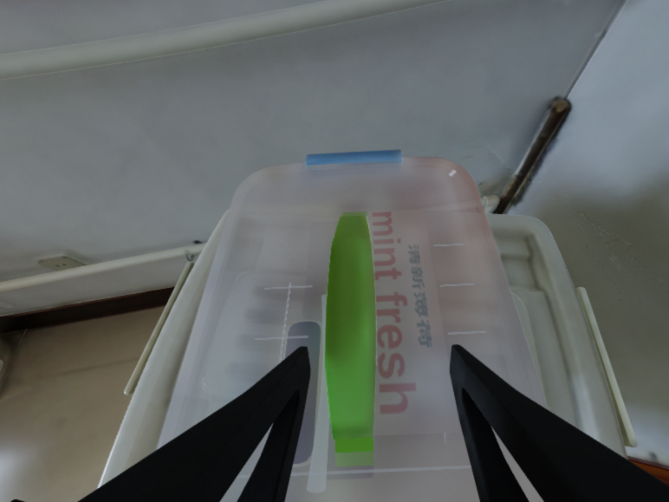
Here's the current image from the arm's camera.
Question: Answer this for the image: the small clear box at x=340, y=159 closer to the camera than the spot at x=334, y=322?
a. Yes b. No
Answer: b. No

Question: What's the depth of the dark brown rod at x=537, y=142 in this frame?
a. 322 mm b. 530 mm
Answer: b. 530 mm

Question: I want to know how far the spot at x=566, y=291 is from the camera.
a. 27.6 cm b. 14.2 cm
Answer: a. 27.6 cm

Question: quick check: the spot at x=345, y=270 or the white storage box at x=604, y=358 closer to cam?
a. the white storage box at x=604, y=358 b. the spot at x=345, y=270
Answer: b. the spot at x=345, y=270

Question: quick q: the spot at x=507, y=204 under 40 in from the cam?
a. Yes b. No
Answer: a. Yes

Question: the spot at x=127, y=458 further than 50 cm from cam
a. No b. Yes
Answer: a. No

